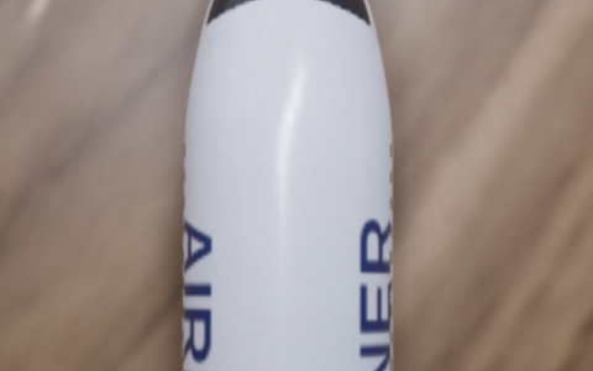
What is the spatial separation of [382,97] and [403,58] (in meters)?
0.019

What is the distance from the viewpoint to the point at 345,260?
11.4 cm

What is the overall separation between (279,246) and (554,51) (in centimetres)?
4.1

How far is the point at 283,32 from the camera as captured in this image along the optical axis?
0.116 m

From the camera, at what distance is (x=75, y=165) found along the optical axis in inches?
5.41

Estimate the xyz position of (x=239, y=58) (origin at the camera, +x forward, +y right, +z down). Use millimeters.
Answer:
(116, -5, -11)

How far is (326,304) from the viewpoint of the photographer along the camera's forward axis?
0.112 meters

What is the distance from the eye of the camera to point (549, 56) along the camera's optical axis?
0.137m

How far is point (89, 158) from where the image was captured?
138 mm

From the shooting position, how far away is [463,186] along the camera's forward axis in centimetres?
13.7

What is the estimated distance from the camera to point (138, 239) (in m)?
0.137

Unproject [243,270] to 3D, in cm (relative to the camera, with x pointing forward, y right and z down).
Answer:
(11.3, -0.4, 0.7)

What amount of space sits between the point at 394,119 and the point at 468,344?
0.023 meters

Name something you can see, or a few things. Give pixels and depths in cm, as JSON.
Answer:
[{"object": "toy airplane", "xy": [263, 260], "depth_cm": 11.2}]
